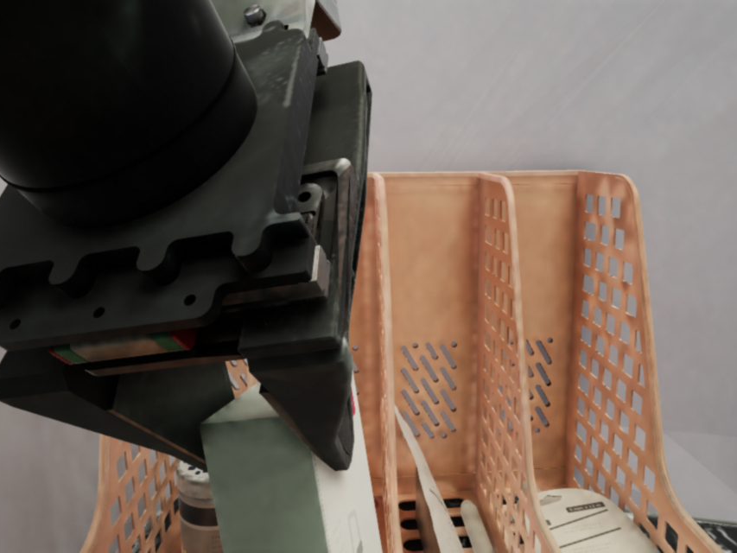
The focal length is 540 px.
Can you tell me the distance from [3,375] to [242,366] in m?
0.314

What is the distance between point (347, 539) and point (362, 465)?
31mm

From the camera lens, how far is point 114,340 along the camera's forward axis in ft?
0.366

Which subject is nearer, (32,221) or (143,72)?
(143,72)

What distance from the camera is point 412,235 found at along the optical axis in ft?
1.390

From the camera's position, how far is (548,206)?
42.2 centimetres

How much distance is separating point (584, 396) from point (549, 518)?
0.336ft

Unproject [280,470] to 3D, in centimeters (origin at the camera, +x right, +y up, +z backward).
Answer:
(-2.6, -5.7, -15.9)

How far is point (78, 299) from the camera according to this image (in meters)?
0.112

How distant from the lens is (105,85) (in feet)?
0.304

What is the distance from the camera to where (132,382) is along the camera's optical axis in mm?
145

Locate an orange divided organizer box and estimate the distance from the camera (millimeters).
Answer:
(466, 229), 424 millimeters

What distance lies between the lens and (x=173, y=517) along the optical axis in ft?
1.385

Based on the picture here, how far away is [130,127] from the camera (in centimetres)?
9.9

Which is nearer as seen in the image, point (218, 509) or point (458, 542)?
point (218, 509)

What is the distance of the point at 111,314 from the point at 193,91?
0.150 feet

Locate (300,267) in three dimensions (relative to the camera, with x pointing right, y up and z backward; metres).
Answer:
(-0.012, 0.002, -0.100)

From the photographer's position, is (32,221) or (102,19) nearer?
(102,19)
